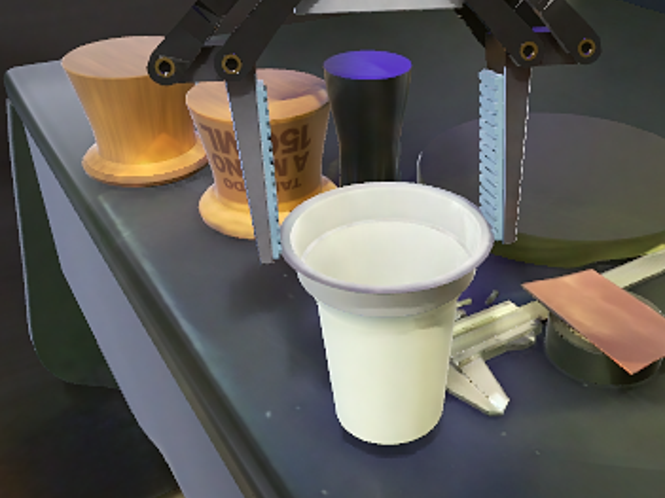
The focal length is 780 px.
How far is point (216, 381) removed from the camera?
0.379 m

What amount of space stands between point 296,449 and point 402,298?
10.9 cm

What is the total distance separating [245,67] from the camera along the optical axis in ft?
0.827

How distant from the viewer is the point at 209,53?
254mm

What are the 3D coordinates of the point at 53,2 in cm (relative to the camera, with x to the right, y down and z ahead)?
(-29.5, -26.3, 88.5)

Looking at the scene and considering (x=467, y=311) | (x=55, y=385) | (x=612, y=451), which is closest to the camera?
(x=612, y=451)

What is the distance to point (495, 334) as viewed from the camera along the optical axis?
38.9cm

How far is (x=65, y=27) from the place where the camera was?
90.2 centimetres

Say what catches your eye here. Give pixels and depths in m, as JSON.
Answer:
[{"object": "tape roll", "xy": [563, 349], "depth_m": 0.365}, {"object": "white cup", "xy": [431, 237], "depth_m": 0.318}]

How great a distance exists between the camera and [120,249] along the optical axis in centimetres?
49.1

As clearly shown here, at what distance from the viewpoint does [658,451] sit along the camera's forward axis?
1.058ft

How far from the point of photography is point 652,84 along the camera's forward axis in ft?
2.293

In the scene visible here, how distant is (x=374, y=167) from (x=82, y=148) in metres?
0.302

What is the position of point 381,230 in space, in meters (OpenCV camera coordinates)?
(0.021, -0.008, 0.324)

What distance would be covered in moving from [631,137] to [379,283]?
311 millimetres

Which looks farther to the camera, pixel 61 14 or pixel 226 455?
pixel 61 14

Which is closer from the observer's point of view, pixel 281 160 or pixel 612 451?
pixel 612 451

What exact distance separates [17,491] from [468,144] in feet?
2.974
